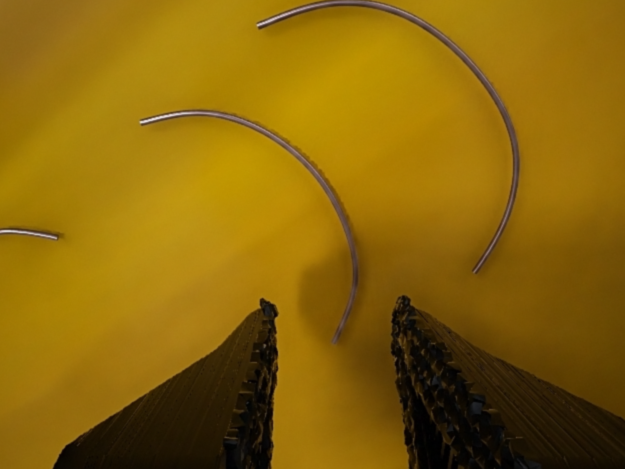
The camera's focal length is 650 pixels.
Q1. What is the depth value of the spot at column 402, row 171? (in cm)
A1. 15.4cm

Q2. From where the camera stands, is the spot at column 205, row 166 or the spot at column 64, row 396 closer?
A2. The spot at column 205, row 166

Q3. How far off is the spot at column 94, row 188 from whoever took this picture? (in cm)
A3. 15.4cm

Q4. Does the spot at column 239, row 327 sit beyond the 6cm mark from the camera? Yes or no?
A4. Yes

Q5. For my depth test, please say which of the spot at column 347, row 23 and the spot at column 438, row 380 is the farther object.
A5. The spot at column 347, row 23

